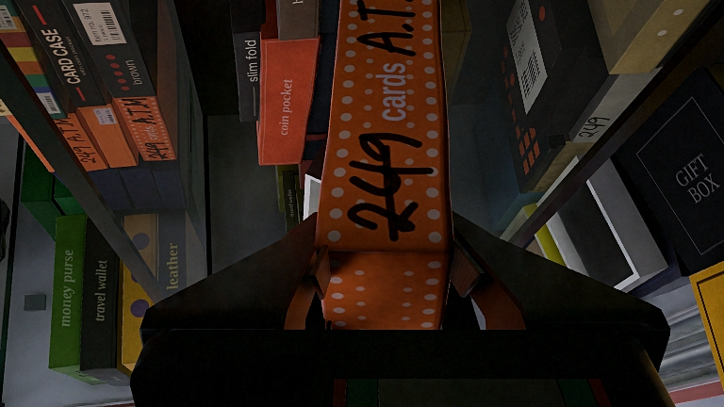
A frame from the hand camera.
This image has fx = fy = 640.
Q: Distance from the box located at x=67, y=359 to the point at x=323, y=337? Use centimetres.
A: approx. 51.8 cm
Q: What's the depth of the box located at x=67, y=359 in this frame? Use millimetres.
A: approx. 531 mm
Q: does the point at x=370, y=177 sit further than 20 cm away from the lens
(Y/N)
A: N
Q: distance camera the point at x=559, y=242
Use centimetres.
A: approx. 61.8 cm
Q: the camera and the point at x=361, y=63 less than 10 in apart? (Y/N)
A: Y
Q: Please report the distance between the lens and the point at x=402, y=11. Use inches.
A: approx. 6.9 in
